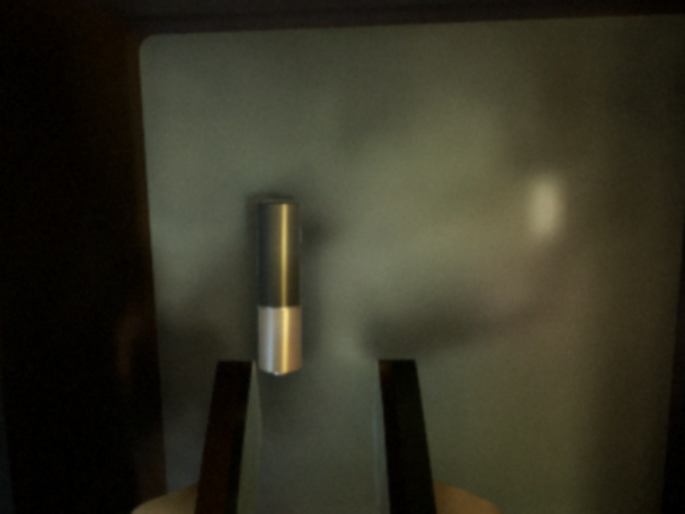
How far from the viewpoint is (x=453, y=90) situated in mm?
163

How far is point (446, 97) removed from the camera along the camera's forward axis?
0.537 ft

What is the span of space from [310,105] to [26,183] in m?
0.068

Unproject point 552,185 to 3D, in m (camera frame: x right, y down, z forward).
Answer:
(0.052, -0.018, 0.167)

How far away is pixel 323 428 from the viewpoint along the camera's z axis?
0.591 feet

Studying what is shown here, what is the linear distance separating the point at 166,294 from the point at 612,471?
126 millimetres

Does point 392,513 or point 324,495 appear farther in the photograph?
point 324,495

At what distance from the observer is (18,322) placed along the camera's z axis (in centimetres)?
13.3

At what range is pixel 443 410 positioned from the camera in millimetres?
178

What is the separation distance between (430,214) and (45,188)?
8.9 centimetres

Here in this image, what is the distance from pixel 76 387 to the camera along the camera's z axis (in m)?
0.151

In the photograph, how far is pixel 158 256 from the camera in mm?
173

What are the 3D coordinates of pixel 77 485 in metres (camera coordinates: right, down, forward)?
(-0.061, 0.052, 0.153)

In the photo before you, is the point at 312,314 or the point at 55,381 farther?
the point at 312,314

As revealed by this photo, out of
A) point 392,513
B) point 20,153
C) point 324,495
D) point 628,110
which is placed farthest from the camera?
point 324,495

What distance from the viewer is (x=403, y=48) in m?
0.162

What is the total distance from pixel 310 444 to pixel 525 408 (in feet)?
0.189

